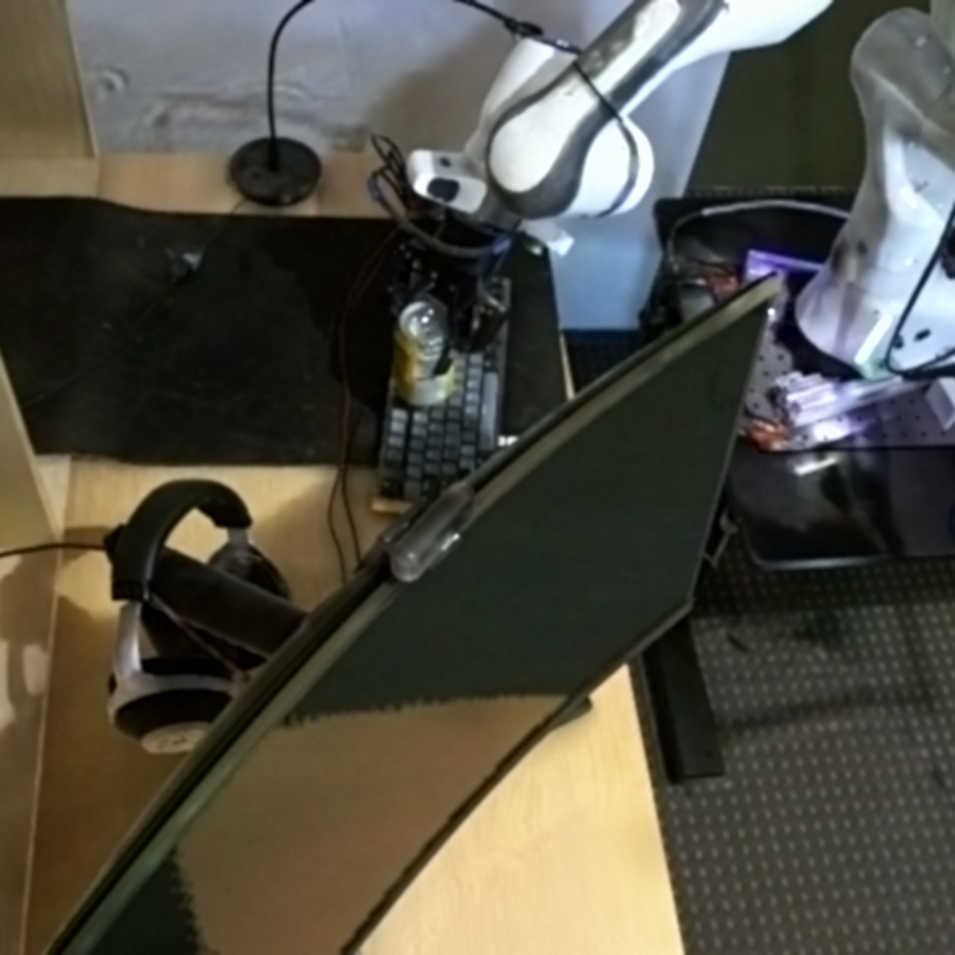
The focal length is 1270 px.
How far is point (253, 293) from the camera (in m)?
1.568
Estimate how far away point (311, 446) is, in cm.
144.1
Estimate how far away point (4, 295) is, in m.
1.503
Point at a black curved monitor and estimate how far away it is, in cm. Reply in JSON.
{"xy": [456, 677], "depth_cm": 89.6}
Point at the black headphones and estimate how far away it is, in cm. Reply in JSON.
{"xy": [166, 701], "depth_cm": 100.3}
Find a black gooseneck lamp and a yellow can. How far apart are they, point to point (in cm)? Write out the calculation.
Black gooseneck lamp: at (255, 170), depth ≈ 167.1 cm
Yellow can: at (416, 375), depth ≈ 134.2 cm
Gap in the image plane ≈ 37.4 cm
Depth gap = 167.1 - 134.2 = 32.9 cm
Straight-line distance = √(gap in the image plane² + depth gap²) = √(37.4² + 32.9²) = 49.8 cm
